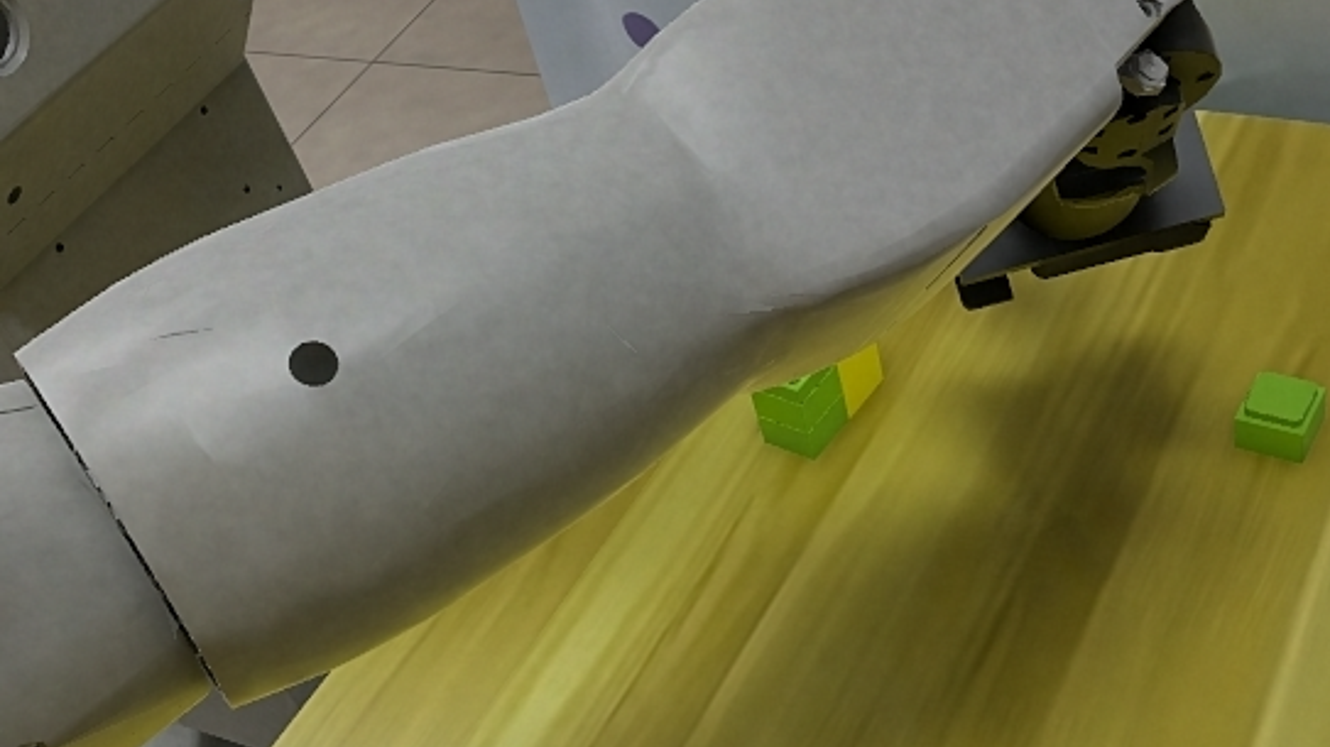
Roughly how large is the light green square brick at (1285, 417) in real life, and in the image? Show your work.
True size ~ 3.7 cm
Edges: (1242, 406), (1320, 426)
Size in the image = sqrt((1320 - 1242)**2 + (426 - 406)**2) = 81 px
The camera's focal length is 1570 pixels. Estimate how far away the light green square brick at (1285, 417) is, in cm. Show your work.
Depth = focal length * true size / size in the image = 1570 * 3.7 / 81 = 71.7 cm
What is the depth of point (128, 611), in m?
0.33
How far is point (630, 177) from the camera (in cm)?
37.7
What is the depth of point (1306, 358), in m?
0.75
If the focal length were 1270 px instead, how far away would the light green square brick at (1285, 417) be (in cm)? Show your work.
Depth = focal length * true size / size in the image = 1270 * 3.7 / 81 = 58.0 cm
